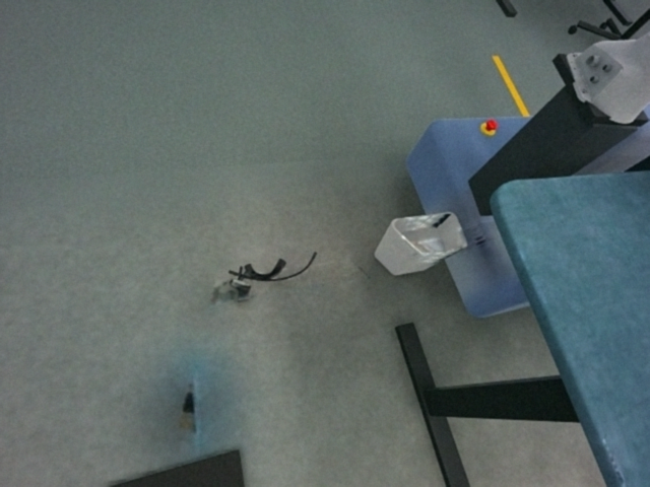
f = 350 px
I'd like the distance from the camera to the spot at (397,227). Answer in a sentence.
In this image, the depth of the spot at (397,227) is roughly 1.25 meters.
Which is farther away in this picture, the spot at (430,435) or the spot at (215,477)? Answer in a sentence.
Measured from the camera, the farther of the spot at (430,435) and the spot at (215,477) is the spot at (430,435).
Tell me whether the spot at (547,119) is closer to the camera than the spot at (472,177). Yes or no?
yes
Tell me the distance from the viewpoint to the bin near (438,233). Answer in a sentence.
From the viewpoint of this photo, the bin near (438,233) is 1.33 meters away.
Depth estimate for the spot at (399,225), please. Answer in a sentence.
The range from the camera to the spot at (399,225) is 1.24 meters.
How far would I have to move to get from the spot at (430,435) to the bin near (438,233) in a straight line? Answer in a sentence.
The direct distance between the spot at (430,435) and the bin near (438,233) works out to 0.70 meters.
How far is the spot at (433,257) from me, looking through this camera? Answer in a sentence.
Looking through the camera, the spot at (433,257) is about 1.23 meters away.
